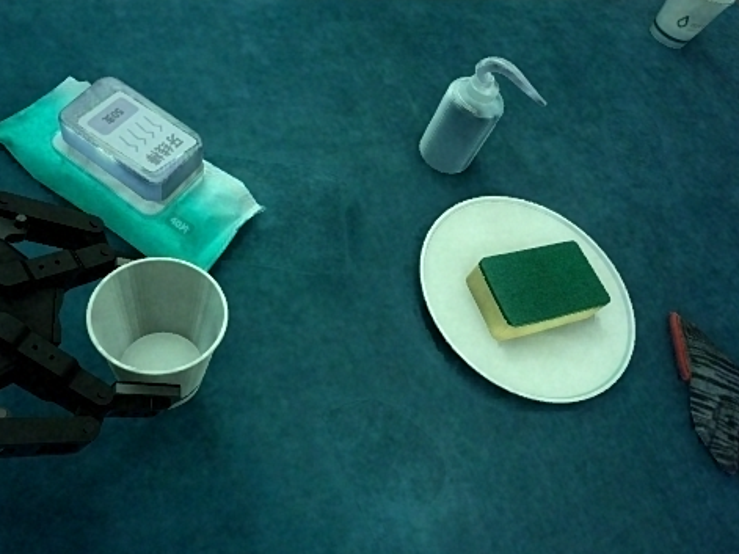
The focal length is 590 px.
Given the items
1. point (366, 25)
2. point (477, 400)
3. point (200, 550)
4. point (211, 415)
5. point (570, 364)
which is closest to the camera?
point (200, 550)

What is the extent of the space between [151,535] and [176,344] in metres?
0.120

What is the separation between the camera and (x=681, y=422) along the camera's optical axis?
52.0 cm

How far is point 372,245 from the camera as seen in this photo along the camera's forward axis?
51.8 cm

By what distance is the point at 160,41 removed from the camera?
0.567 m

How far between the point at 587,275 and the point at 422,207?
156 mm

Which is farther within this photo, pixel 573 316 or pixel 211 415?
pixel 573 316

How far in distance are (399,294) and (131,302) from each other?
0.754 feet

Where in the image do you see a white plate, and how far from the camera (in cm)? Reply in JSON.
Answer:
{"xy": [604, 339], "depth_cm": 52.8}

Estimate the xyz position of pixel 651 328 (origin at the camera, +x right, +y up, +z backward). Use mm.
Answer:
(260, -48, -564)

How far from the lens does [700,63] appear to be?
0.831 meters

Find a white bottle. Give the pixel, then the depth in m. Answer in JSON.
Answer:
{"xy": [447, 149], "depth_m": 0.560}

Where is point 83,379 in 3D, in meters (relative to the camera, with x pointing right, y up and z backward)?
(-0.143, -0.051, -0.283)

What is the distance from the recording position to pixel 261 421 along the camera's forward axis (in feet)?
1.351

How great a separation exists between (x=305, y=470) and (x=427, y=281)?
185 mm

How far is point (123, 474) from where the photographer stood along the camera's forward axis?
0.368 meters

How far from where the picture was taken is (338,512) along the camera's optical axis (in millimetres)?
397

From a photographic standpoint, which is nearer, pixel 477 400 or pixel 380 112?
pixel 477 400

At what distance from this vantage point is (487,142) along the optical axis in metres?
0.629

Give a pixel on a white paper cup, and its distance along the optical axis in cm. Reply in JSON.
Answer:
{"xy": [126, 309], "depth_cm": 34.6}
